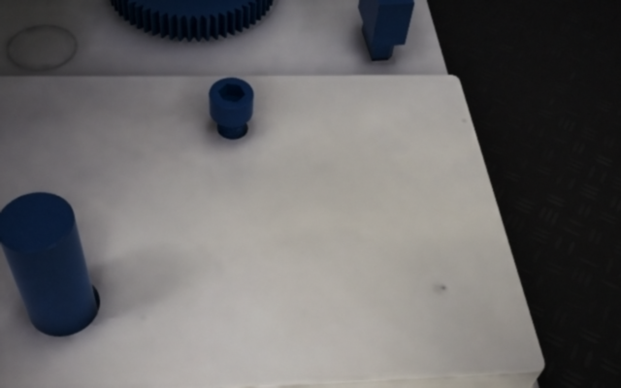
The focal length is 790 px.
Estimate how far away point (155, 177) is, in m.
0.221
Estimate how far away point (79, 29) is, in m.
0.275
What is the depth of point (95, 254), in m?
0.204
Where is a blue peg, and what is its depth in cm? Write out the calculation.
Location: (57, 253)
Endpoints: (11, 273), (84, 255)
Apparent size = sqrt((84 - 11)^2 + (273 - 255)^2) = 75 px
True size: about 1.6 cm
Distance = focal length * true size / apparent size = 790 * 1.6 / 75 = 16.9 cm
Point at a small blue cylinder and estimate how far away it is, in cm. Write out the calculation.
Location: (225, 109)
Endpoints: (231, 77), (231, 139)
Apparent size = 139 - 77 = 62 px
True size: about 1.9 cm
Distance = focal length * true size / apparent size = 790 * 1.9 / 62 = 24.2 cm
